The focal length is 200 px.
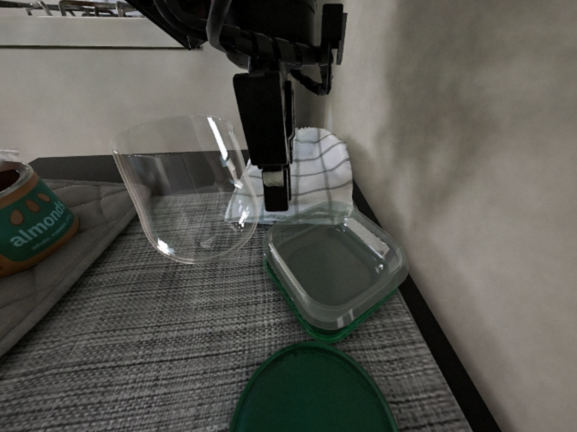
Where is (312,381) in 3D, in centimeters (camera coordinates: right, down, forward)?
(1.5, 9.6, 12.3)

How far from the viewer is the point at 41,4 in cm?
36.4

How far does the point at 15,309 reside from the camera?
5.92 inches

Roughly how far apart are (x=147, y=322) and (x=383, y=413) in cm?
16.0

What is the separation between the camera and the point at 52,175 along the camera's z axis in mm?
305

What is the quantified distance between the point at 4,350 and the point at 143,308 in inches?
2.84

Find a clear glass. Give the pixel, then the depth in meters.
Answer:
(194, 172), 0.116 meters

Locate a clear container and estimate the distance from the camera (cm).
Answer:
[350, 259], 17.9 cm

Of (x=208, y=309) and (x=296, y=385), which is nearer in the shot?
(x=296, y=385)

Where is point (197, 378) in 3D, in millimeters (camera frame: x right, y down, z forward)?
(-55, 98, 129)

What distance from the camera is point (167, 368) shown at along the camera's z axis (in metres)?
0.133

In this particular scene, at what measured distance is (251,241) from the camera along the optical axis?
20.6 centimetres

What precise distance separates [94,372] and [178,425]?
64mm

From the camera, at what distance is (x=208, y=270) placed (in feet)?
0.601

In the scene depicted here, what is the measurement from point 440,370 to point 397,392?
0.108 ft

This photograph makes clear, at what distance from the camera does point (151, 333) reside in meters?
0.148

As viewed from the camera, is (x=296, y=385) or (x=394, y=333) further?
(x=394, y=333)

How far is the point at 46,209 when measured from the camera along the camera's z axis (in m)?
0.176

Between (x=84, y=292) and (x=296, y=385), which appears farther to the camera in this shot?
(x=84, y=292)
